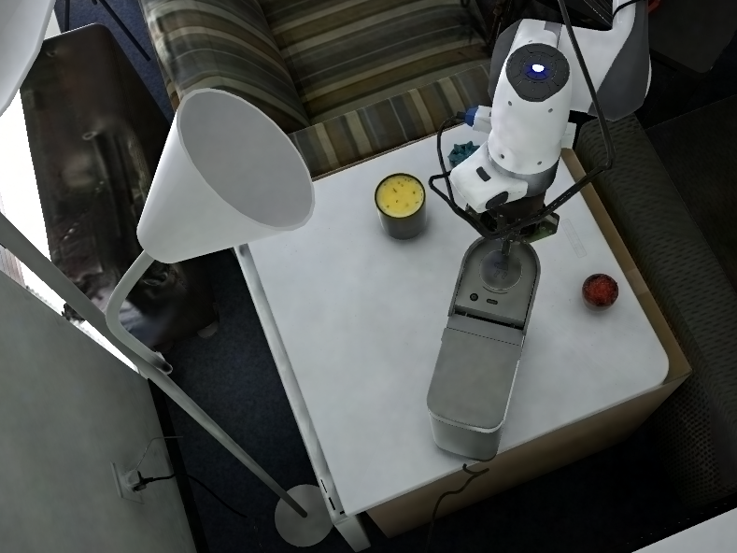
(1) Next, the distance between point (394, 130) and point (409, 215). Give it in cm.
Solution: 30
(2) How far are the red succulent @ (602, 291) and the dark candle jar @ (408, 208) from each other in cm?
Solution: 36
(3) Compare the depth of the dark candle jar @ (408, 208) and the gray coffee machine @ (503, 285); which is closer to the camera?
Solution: gray coffee machine
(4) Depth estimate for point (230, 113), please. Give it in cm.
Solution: 65
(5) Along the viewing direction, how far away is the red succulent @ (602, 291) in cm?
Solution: 146
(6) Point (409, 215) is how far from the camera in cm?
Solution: 151
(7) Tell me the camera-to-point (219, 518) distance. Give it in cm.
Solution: 213
